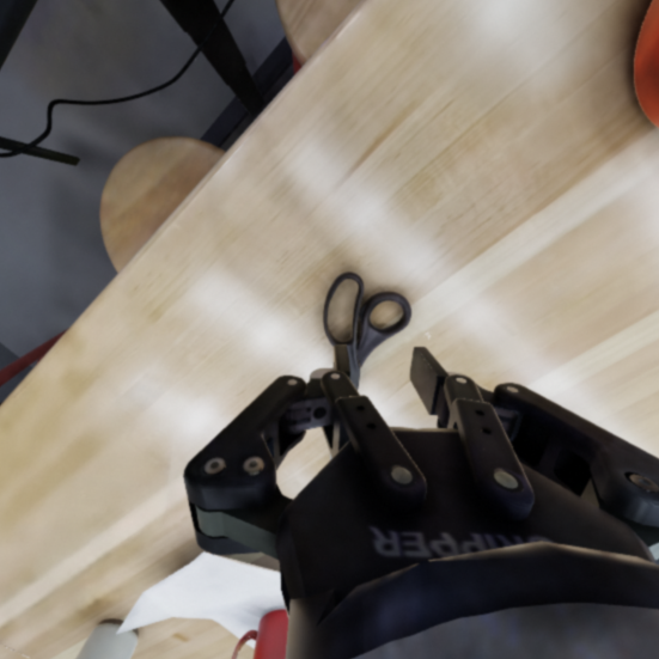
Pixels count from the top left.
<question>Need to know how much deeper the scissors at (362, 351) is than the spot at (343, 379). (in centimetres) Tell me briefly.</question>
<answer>By about 12.0 cm.</answer>
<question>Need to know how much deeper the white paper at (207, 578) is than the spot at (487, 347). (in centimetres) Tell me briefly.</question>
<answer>By about 8.7 cm.</answer>
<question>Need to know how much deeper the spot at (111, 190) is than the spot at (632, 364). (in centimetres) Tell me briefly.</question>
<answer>By about 22.7 cm.</answer>
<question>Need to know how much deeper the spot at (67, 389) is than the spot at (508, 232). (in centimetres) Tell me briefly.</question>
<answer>By about 4.8 cm.</answer>
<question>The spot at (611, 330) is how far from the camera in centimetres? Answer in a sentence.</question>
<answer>That's 24.6 cm.</answer>
